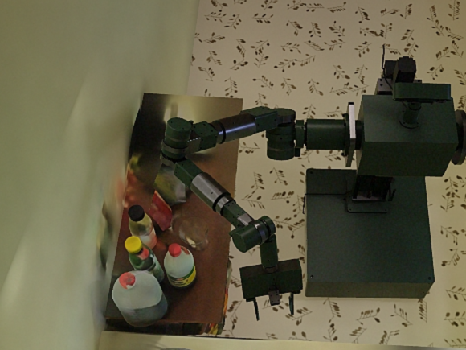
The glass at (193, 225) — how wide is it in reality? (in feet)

0.3 feet

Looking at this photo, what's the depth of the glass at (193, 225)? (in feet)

7.1 feet

